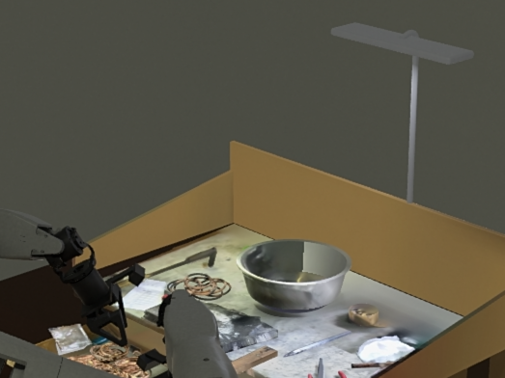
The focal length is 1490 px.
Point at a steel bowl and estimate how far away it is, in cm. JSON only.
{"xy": [300, 280], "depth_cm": 319.0}
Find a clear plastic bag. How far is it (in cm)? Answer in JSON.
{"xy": [70, 334], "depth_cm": 309.9}
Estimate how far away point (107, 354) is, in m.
2.979
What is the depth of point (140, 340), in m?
3.158
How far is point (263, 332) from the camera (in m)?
2.934
